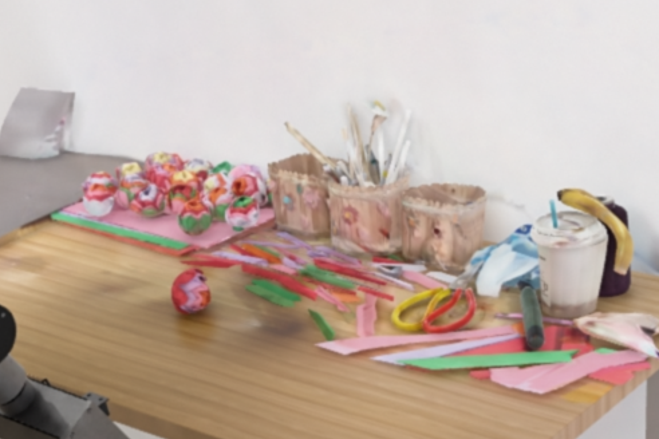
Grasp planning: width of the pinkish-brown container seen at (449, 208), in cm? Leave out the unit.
11
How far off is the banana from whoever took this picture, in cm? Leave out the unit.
168
